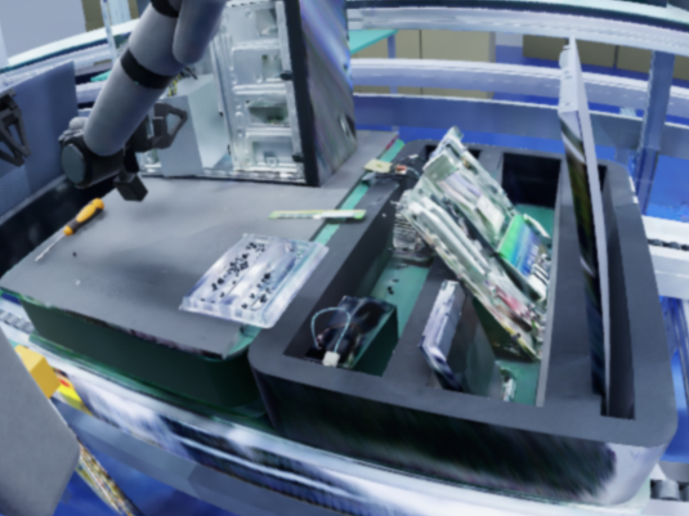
The scene depth at the motherboard seen at (510, 273) is 56.6cm.
In the depth comparison of the spot at pixel (644, 429) and the spot at pixel (217, 52), the closer one is the spot at pixel (644, 429).
The photo places the drive seen at (464, 344) at a depth of 43.1cm.
Along the camera's viewing axis, the spot at pixel (330, 61) is 68.2cm out.
From the lens, the clear plastic parts tray seen at (269, 258) is about 55.2cm away.
With the spot at pixel (647, 453) set to zero depth, the spot at pixel (169, 386) sits at 24.6cm.
The spot at pixel (135, 73) is at a depth of 41.2cm.
